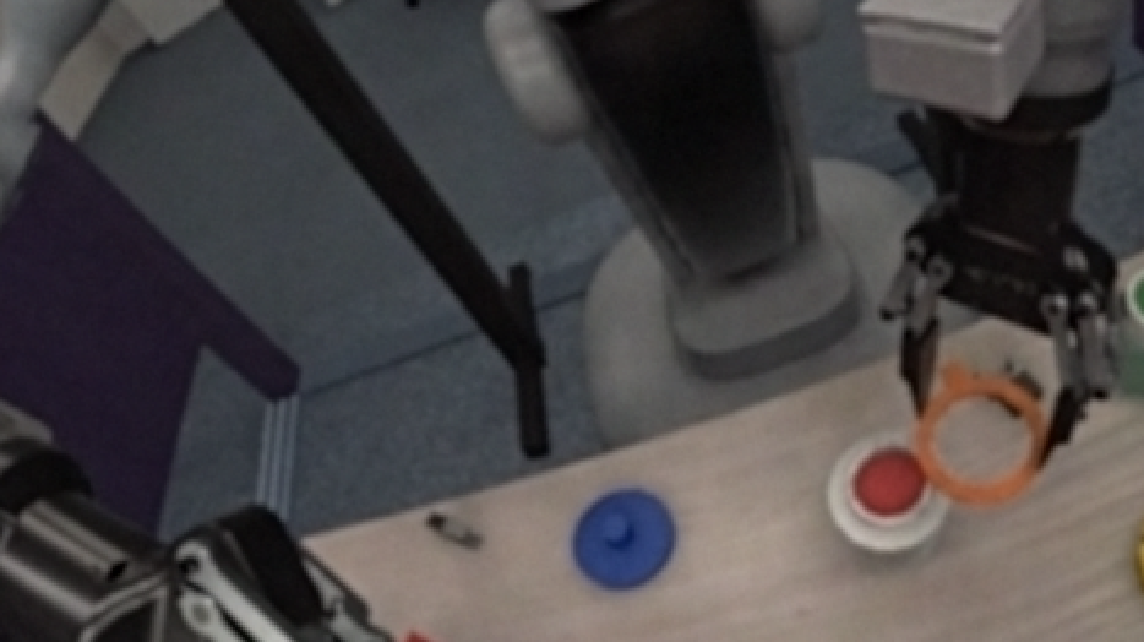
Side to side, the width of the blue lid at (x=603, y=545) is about 69 mm.
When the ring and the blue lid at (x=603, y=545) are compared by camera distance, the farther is the blue lid.
